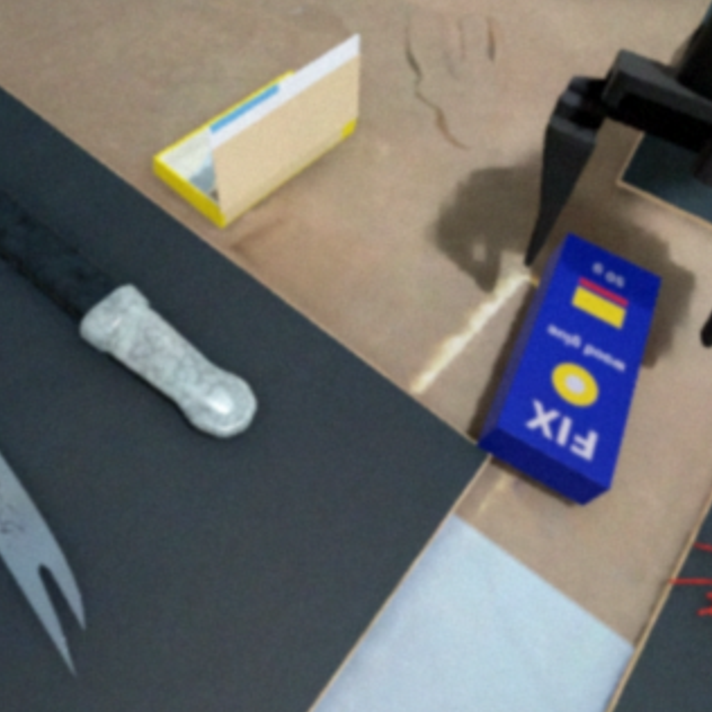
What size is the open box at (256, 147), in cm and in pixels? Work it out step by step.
Actual size ≈ 12.3 cm
Edge pixels: (182, 195), (358, 84)
Size in the image = √((358 − 182)² + (195 − 84)²) = 208 px
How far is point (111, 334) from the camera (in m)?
0.33
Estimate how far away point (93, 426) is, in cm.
31.9
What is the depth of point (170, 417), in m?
0.32
